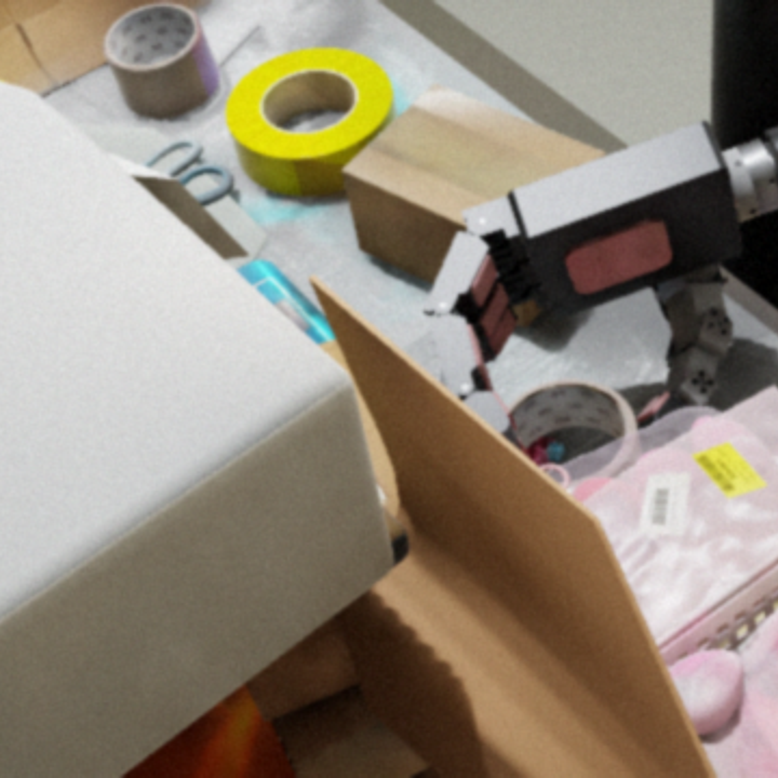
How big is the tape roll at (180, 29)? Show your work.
Actual span ≈ 8.3 cm
Edge pixels: (114, 79), (207, 42)
Span in pixels = sqrt((207 - 114)^2 + (79 - 42)^2) = 100 px
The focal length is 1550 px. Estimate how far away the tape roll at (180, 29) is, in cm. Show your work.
Distance = focal length * actual span / span in pixels = 1550 * 8.3 / 100 = 128.7 cm
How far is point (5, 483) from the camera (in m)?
0.52
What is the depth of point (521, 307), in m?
1.12
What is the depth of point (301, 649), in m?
0.75
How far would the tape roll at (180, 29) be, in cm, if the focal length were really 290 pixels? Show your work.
Distance = focal length * actual span / span in pixels = 290 * 8.3 / 100 = 24.1 cm
